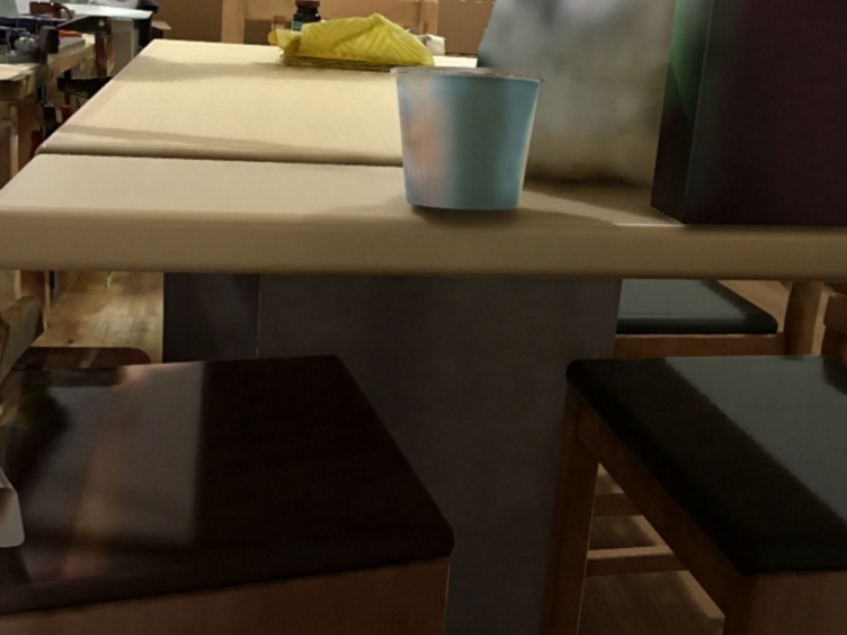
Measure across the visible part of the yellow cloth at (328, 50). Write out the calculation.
Real span: about 21.4 cm
Edge pixels: (275, 58), (417, 38)
Span in the image = sqrt((417 - 275)^2 + (58 - 38)^2) = 143 px
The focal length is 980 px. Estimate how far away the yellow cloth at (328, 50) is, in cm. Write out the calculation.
Depth = focal length * real span / span in the image = 980 * 21.4 / 143 = 146.7 cm
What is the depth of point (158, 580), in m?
0.717
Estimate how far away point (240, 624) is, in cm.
74.2
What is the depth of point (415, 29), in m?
2.078
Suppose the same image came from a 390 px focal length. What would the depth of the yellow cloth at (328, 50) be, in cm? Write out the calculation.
Depth = focal length * real span / span in the image = 390 * 21.4 / 143 = 58.4 cm
